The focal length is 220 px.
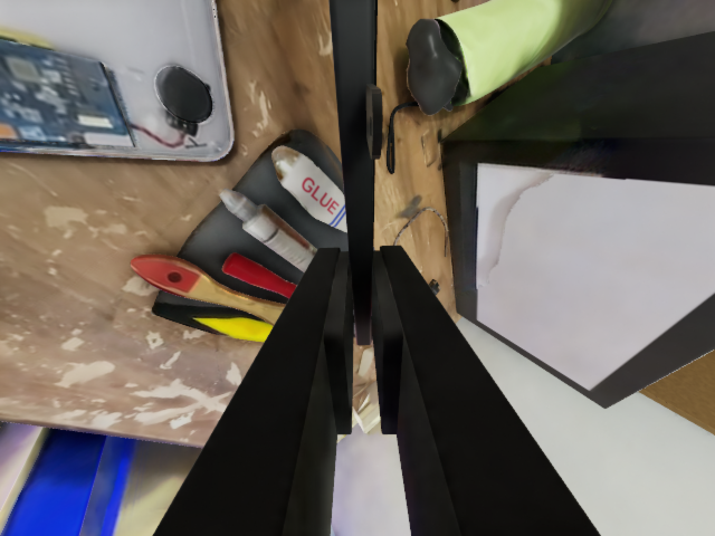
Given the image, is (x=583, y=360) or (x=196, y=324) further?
(x=583, y=360)

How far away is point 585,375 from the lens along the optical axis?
11.43 inches

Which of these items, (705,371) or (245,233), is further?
(705,371)

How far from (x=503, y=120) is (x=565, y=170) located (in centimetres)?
8.5

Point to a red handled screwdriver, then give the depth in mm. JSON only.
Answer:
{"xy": [264, 278], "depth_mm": 167}

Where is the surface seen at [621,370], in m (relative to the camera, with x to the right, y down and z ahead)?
(0.297, 0.115, 0.243)

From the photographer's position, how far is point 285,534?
0.050 ft

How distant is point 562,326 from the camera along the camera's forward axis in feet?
0.88

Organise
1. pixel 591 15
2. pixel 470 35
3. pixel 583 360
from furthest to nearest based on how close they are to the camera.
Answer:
pixel 583 360, pixel 591 15, pixel 470 35

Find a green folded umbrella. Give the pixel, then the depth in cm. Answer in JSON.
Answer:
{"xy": [480, 56], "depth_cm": 15.8}

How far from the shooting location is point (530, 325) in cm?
31.3

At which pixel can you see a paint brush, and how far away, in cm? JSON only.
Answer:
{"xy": [172, 281], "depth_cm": 14.3}

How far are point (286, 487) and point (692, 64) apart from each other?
337 millimetres

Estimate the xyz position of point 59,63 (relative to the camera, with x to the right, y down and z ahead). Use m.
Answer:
(-0.122, -0.084, 0.088)

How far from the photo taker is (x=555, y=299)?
9.84 inches

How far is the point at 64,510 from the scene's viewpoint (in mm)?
151

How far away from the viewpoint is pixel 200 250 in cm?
15.4

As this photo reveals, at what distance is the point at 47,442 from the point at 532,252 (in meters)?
0.46

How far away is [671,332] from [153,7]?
40.5cm

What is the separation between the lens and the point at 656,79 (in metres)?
0.16

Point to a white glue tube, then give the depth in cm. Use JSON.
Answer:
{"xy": [288, 164], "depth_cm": 14.9}
